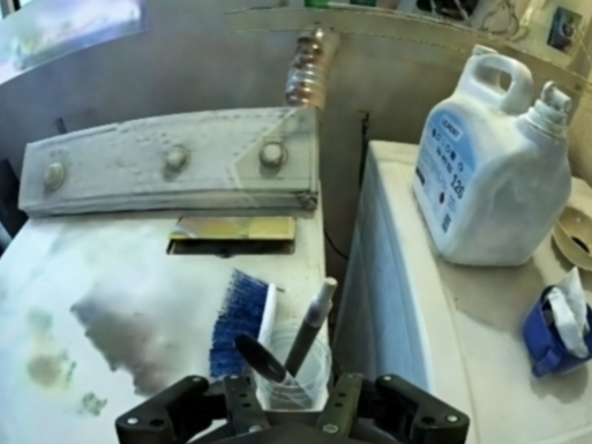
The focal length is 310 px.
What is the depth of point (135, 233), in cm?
55.2
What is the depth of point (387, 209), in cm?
47.6
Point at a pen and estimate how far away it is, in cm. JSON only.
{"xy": [320, 314], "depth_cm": 14.7}
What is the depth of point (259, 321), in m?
0.391
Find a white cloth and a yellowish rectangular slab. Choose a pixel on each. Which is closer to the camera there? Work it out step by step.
White cloth: at (571, 305), depth ≈ 25.4 cm
Yellowish rectangular slab: at (275, 227), depth ≈ 52.3 cm
Compare the depths: 25.4 < 52.3
Closer to the camera: white cloth
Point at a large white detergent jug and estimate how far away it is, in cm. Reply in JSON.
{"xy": [511, 162], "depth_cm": 25.3}
